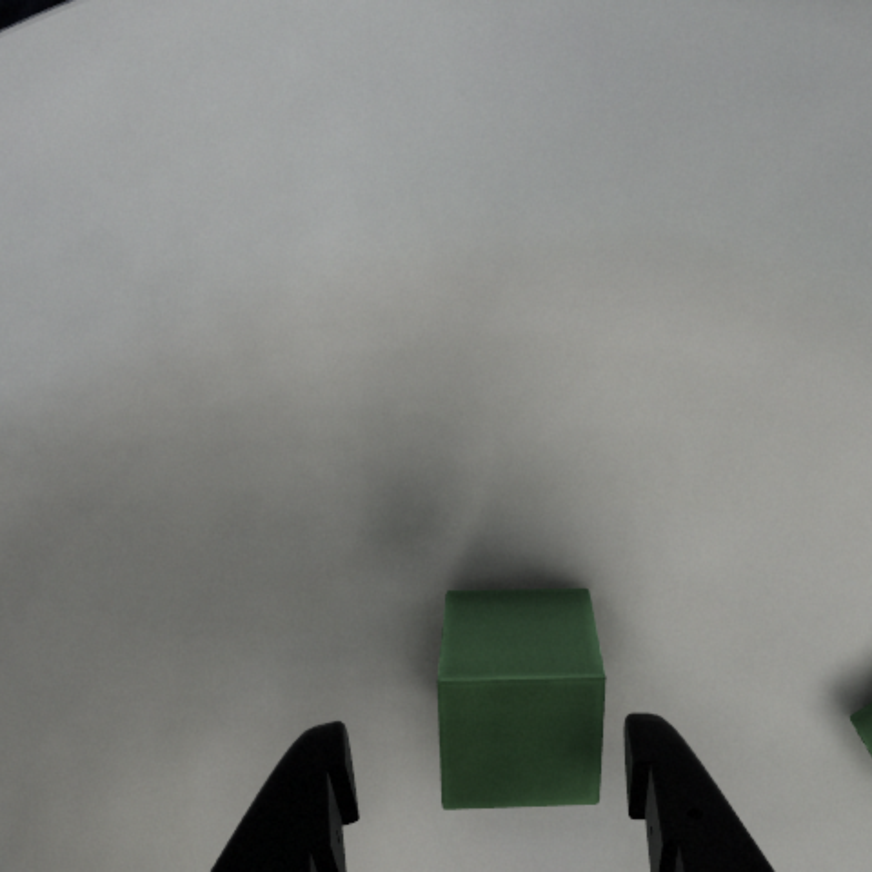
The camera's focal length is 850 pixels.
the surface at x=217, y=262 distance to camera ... 9.4 centimetres
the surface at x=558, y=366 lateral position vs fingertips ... right 0.4 centimetres
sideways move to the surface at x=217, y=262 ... left 3.4 centimetres
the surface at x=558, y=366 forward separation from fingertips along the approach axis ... 2.7 centimetres
